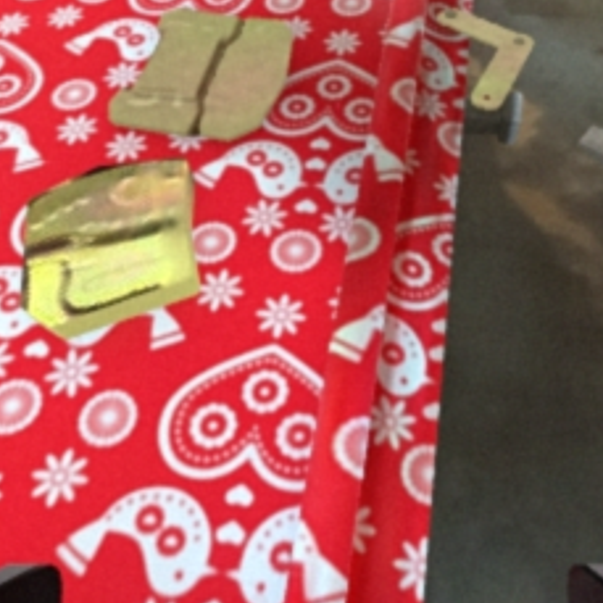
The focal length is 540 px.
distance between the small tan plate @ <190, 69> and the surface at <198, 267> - 10.3 centimetres
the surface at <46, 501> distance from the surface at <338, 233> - 13.8 centimetres
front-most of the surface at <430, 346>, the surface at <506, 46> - the surface at <430, 346>
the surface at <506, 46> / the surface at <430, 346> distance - 14.9 centimetres
